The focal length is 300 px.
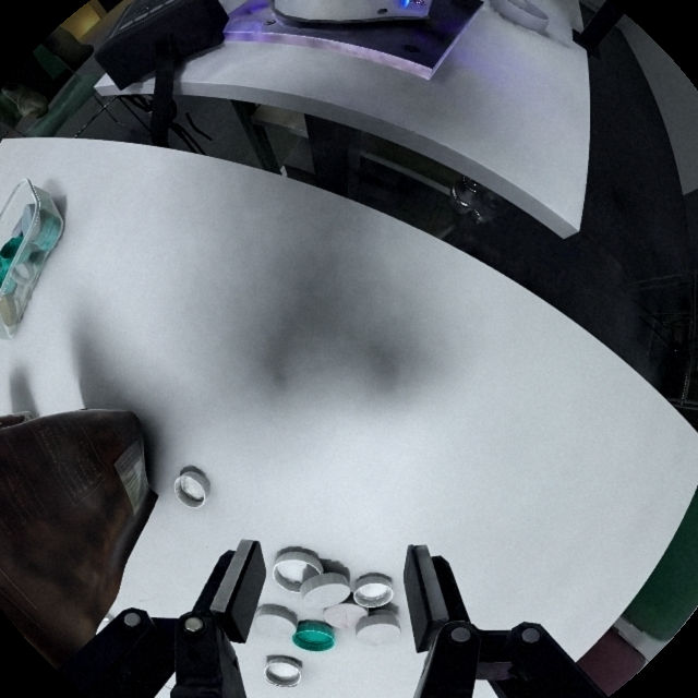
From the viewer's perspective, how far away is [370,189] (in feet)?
2.291

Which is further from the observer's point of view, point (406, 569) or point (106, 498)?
point (106, 498)

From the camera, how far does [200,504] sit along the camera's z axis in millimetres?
190

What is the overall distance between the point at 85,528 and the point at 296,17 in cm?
43.8

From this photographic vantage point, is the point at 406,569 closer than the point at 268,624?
Yes

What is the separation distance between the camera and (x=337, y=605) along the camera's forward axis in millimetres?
185

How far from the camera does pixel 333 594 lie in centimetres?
17.9

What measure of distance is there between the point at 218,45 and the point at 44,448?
15.57 inches

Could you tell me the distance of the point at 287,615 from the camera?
0.190m

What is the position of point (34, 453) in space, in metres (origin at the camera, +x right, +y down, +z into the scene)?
(-0.195, 0.064, 0.103)

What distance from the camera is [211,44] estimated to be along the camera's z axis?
0.171 meters

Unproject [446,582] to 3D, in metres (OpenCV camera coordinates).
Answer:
(0.032, 0.076, 0.073)

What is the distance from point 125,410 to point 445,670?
263mm

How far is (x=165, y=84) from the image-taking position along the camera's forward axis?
174mm

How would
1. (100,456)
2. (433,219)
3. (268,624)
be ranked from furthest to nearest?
(433,219) → (268,624) → (100,456)

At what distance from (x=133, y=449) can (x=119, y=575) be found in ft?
0.319

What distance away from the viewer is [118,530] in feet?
0.431
